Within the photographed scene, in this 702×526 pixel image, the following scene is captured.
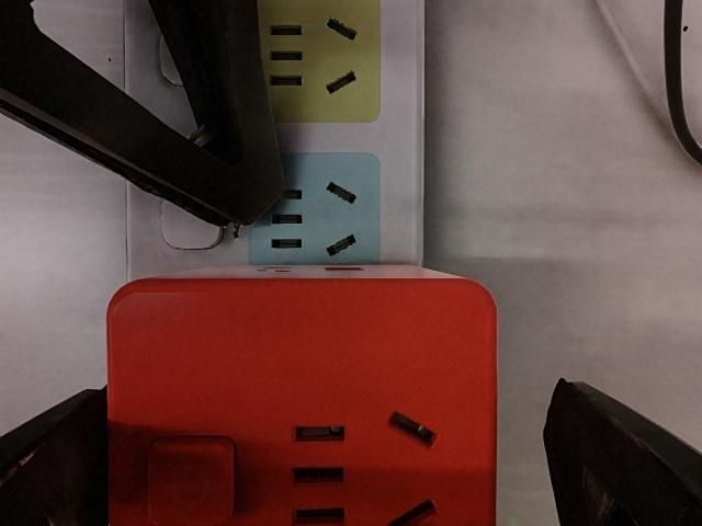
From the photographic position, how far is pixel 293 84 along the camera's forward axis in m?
0.144

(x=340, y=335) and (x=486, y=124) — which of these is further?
(x=486, y=124)

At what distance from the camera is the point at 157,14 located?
12.0cm

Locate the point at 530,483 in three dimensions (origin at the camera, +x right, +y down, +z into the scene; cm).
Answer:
(5.7, 7.0, 17.2)

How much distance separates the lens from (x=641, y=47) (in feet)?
0.553

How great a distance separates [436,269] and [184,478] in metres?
0.108

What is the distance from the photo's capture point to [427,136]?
6.63 inches

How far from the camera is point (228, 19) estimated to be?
0.352ft

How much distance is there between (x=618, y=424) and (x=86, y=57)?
172mm

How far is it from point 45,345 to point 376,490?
131 mm

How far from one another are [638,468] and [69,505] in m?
0.079

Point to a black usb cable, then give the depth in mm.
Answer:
(683, 134), 152 mm

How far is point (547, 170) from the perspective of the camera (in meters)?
0.169

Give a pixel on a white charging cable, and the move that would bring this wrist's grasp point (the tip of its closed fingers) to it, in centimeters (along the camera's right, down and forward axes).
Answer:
[618, 34], offset (8.3, -9.6, 6.8)

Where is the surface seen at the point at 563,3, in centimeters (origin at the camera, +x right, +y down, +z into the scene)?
(6.5, -8.0, 16.8)

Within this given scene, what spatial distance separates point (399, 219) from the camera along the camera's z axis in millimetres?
140

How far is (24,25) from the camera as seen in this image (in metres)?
0.079

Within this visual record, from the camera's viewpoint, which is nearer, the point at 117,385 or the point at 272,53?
the point at 117,385

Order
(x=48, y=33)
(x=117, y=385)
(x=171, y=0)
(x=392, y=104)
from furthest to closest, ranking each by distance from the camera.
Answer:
(x=48, y=33)
(x=392, y=104)
(x=171, y=0)
(x=117, y=385)
